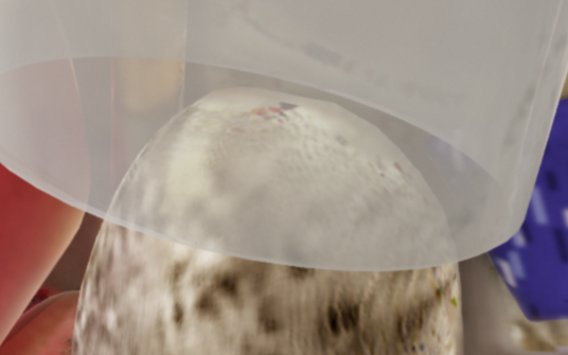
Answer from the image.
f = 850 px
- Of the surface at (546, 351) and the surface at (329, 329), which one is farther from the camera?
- the surface at (546, 351)
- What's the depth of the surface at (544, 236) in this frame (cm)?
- 13.3 cm
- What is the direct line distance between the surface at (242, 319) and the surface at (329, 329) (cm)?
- 1.2 cm
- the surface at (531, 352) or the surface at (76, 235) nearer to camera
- the surface at (531, 352)
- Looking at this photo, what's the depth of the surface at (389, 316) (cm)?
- 12.0 cm
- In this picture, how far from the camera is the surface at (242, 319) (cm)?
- 12.0 cm
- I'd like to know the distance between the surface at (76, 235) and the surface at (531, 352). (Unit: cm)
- 10.4 cm
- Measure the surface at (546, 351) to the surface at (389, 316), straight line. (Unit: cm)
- 4.4 cm
